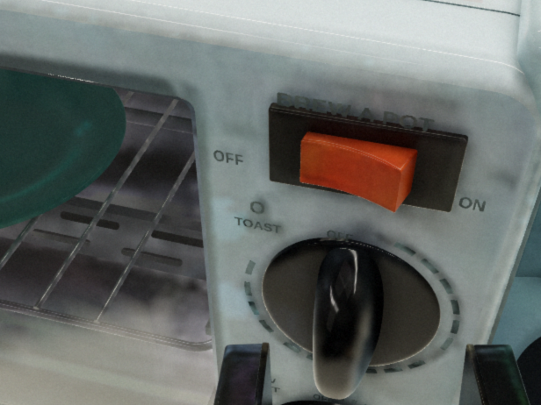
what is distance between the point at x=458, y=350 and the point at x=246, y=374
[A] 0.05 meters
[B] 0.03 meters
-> [A]
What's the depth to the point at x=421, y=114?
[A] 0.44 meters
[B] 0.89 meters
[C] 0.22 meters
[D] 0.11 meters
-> [D]
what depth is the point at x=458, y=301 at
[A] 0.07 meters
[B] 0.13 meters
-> [B]
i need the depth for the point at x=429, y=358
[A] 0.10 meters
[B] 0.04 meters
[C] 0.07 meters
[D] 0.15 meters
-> [D]
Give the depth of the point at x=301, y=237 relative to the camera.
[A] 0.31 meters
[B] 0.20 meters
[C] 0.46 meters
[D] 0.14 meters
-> [D]
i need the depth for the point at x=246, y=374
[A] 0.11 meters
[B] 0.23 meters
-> [A]
